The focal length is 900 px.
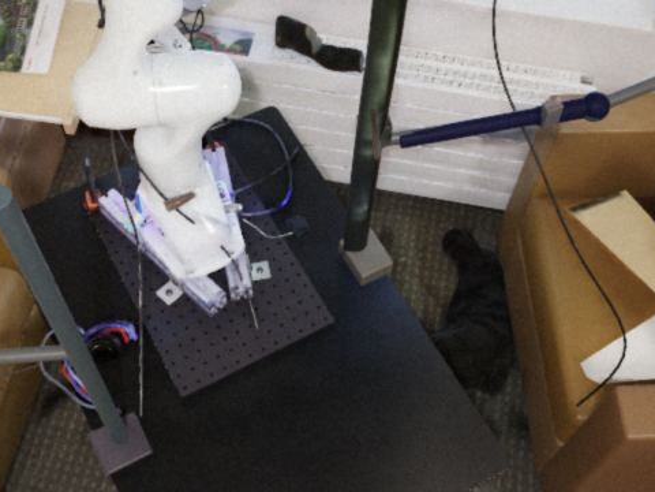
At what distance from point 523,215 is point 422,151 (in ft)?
0.979

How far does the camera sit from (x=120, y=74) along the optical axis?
128.9 centimetres

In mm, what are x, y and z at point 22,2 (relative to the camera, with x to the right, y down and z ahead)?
(-705, -563, 2048)

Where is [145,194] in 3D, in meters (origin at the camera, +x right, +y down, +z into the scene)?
(-0.318, -0.089, 1.555)

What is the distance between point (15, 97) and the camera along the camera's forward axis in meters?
1.916

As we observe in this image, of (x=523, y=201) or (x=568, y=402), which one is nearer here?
(x=568, y=402)

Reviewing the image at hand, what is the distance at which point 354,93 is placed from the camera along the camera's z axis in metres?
2.142

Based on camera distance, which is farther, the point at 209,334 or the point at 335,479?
the point at 209,334

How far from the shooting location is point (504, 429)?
2324 mm

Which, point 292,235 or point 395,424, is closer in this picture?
point 395,424

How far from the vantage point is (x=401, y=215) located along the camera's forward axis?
263.4 centimetres

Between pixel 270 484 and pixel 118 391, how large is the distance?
0.314m

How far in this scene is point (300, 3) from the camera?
6.870 ft

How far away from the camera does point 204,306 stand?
160.6 centimetres

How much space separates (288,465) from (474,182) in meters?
1.106

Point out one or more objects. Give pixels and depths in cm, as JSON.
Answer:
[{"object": "printed paper", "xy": [22, 33], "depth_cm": 200.2}, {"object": "dark twisted strip", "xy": [302, 36], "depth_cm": 206.9}]

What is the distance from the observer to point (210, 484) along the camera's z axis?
1.480 m

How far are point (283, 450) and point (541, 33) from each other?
44.41 inches
